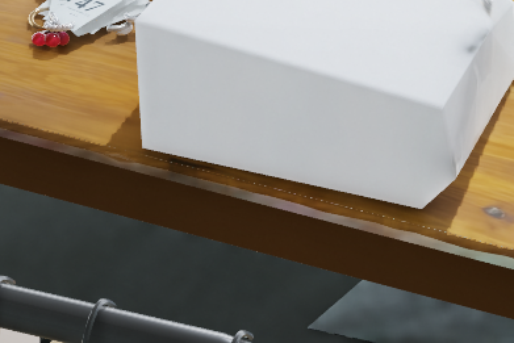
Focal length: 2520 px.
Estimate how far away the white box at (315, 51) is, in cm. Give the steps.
Physical span ≈ 35.6 cm
Endpoints: (141, 13), (504, 92)
Span in pixels = √((504 − 141)² + (92 − 13)²) = 371 px
Depth = focal length × physical span ÷ span in pixels = 2520 × 35.6 ÷ 371 = 241.8 cm
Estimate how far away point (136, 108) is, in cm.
246.6
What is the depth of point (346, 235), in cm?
237.4
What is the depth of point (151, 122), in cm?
238.2
